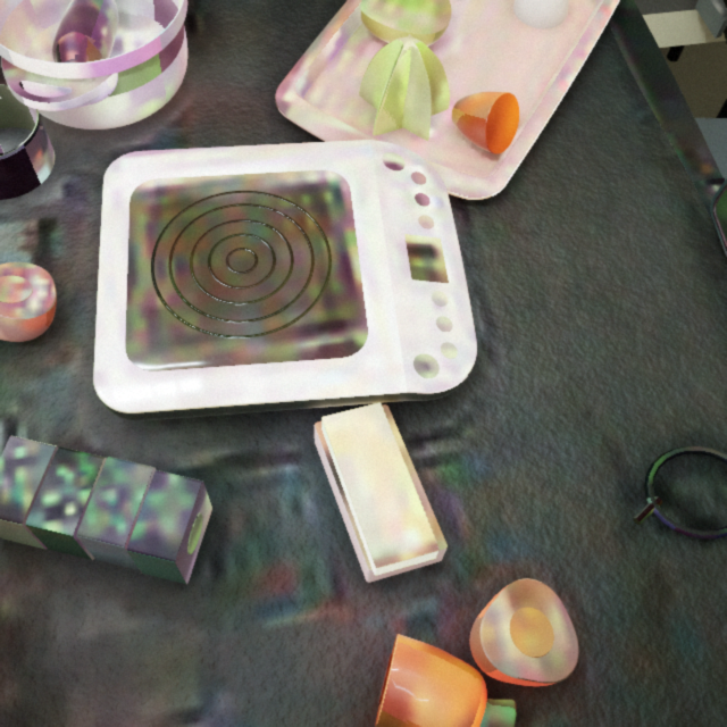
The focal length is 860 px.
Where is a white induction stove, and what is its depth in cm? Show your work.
Location: (258, 261)
Endpoints: (97, 289), (463, 263)
Size in pixels = √((463 - 97)² + (289 - 263)²) = 367 px
Real size ≈ 18.3 cm
Depth = focal length · real size / size in pixels = 860 · 18.3 / 367 = 42.9 cm
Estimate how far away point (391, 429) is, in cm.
38.4
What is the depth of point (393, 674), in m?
0.329
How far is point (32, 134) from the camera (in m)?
0.457
